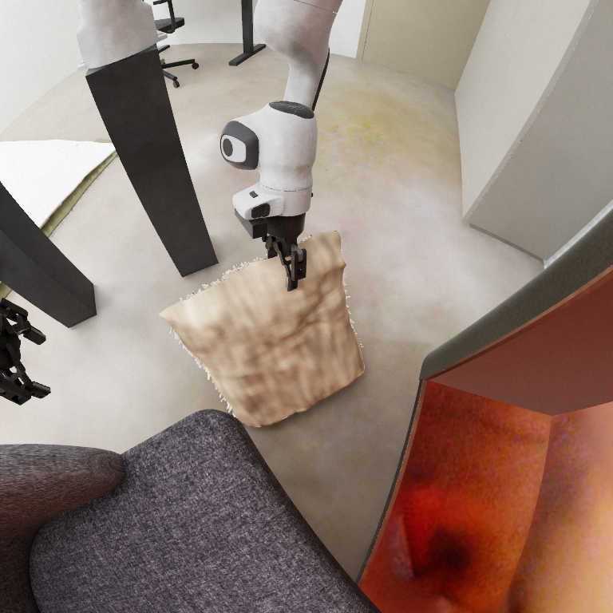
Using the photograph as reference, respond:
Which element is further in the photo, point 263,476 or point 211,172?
point 211,172

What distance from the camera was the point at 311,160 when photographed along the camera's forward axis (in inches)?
16.76

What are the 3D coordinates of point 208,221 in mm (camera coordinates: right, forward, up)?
(-381, 1107, 331)

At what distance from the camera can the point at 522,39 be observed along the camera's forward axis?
0.642 m

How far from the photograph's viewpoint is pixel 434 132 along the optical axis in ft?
4.936

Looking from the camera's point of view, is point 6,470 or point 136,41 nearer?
point 6,470

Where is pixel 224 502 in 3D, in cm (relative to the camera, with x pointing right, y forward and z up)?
(-11.6, 35.7, -27.8)

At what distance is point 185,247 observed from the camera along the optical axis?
874 mm

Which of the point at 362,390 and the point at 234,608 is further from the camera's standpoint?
the point at 362,390

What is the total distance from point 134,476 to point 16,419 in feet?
3.072

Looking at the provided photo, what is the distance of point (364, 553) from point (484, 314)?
93.2 cm

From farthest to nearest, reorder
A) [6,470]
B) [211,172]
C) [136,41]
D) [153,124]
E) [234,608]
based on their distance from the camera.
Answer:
1. [211,172]
2. [153,124]
3. [136,41]
4. [234,608]
5. [6,470]

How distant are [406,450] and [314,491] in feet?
0.944

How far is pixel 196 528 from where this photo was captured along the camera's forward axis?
1.097 ft

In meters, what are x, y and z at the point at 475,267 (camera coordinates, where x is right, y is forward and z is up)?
(0.694, 1.105, 0.159)

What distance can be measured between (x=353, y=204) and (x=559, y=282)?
0.924 m

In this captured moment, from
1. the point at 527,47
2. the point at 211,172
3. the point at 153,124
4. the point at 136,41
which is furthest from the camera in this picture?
the point at 211,172

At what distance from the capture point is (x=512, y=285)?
1088 mm

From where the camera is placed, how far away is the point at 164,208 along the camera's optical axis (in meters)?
0.704

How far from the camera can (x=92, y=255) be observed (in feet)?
3.342

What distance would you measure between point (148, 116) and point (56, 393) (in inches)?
37.51

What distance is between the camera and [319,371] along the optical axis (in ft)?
2.435

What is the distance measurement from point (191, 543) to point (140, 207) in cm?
124.4
